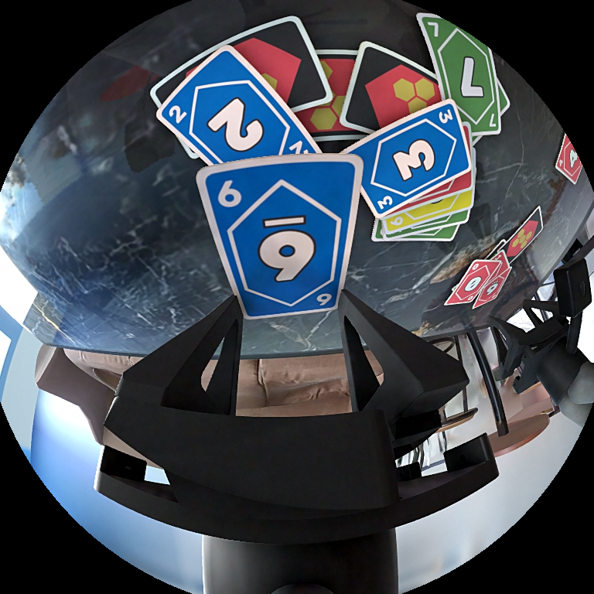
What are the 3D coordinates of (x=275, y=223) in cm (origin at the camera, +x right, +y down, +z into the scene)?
(-0.8, -2.7, 7.7)

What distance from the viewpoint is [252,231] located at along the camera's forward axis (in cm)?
7.8

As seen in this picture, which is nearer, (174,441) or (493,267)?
(174,441)

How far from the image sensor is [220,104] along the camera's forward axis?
0.246 ft

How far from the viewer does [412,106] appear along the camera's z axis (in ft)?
0.252

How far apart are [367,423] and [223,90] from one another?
0.142 m

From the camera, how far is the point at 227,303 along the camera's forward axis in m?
0.095

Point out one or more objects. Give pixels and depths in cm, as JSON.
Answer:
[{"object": "blue card", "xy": [293, 205], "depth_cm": 7.2}, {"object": "yellow card", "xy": [466, 199], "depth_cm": 12.2}, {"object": "green card", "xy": [475, 129], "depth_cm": 7.7}]

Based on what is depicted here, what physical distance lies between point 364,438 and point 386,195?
5.32 inches

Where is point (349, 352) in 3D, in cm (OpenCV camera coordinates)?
(2.5, 2.7, 10.1)

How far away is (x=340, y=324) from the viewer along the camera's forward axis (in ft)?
0.378

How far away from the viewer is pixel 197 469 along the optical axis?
0.032 m

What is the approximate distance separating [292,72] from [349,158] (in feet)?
0.222

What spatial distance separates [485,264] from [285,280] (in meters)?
0.237

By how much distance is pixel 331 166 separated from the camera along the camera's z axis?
0.062 metres

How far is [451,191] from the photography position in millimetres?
117

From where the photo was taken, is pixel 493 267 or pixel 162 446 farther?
pixel 493 267

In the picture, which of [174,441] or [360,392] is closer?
[174,441]
